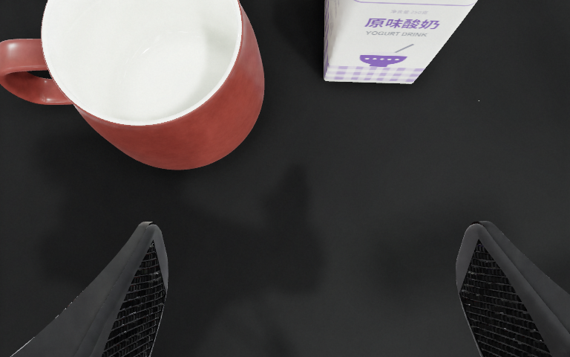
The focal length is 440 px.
Query: Compared with the spot at (x=57, y=18), is the spot at (x=487, y=122) closer to the camera?
A. Yes
B. No
Result: B
Query: What depth does the camera see the spot at (x=334, y=343) at?
A. 9.6 inches
B. 6.4 inches
Result: A
Query: Is the spot at (x=499, y=237) more in the foreground than the spot at (x=148, y=173)?
A. Yes
B. No
Result: A
